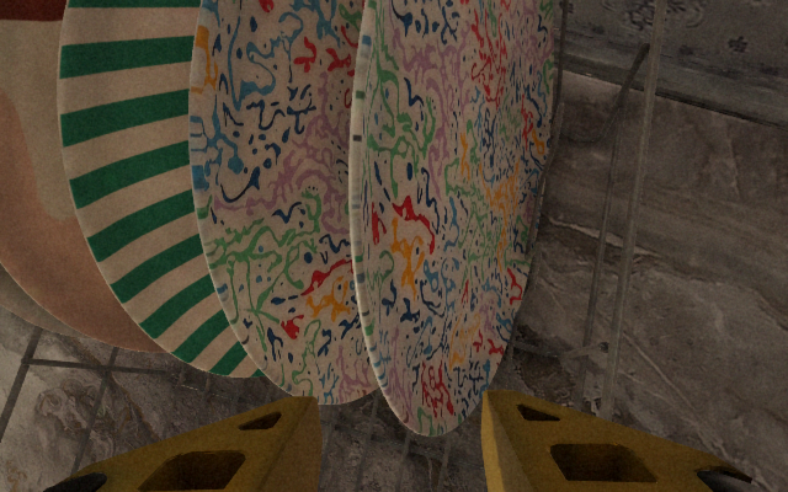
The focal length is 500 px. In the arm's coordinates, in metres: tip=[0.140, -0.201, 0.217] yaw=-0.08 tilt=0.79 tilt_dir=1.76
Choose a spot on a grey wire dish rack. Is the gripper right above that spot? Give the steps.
Grey wire dish rack: at (621, 97)
Where the gripper would land: (509, 397)
Error right in the image ≈ 0.078 m
Error up in the image ≈ 0.162 m
Image right, in the arm's axes = (cos(yaw), sin(yaw)) = (cos(-0.08), sin(-0.08)) = (0.997, -0.080)
Image up, in the arm's axes = (-sin(yaw), cos(yaw)) = (0.080, 0.997)
Move = error right * image right + error up * image up = 0.078 * (0.997, -0.080) + 0.162 * (0.080, 0.997) = (0.091, 0.155) m
Goal = tip + move = (0.140, -0.201) + (0.091, 0.155) = (0.231, -0.046) m
Length of the move = sqrt(0.091^2 + 0.155^2) = 0.180 m
Lined up (within 0.02 m)? 0.180 >= 0.02, so no
